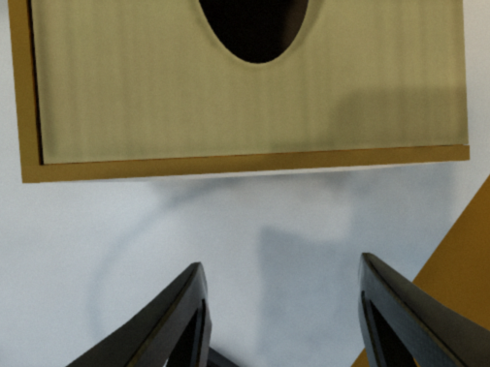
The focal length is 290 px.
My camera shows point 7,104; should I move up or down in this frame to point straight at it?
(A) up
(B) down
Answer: A
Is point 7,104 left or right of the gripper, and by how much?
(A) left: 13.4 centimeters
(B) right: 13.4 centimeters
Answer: A
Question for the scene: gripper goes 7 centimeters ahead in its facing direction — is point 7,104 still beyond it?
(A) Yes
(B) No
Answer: A
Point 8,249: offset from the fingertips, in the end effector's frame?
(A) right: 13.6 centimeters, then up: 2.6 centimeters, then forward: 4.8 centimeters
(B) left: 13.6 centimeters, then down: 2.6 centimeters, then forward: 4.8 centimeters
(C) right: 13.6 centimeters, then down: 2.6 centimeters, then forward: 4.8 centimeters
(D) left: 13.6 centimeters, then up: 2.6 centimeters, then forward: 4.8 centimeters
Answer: B
